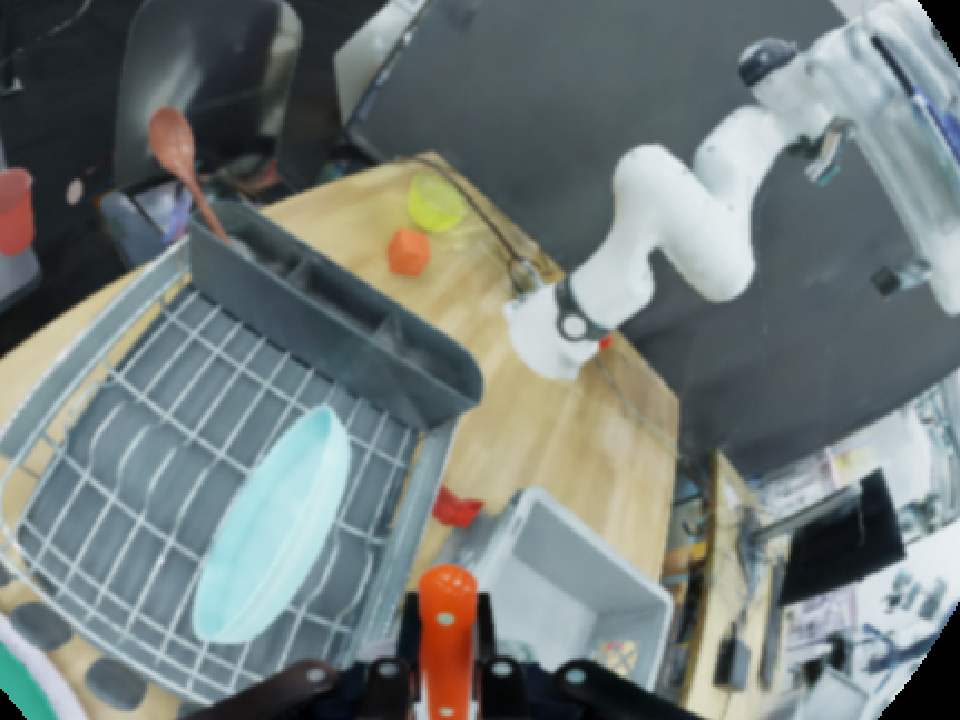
Input: aim check on the light blue plate at (266, 582), tolerance 2 inches
Output: no
Input: what's the side-to-side gap from the fingers to the brown wooden spoon at (179, 141)
Output: That's 9.0 inches to the left.
Input: Up or down in my own frame, to aim at the cutlery caddy at (370, 353)?
Output: The gripper should go up.
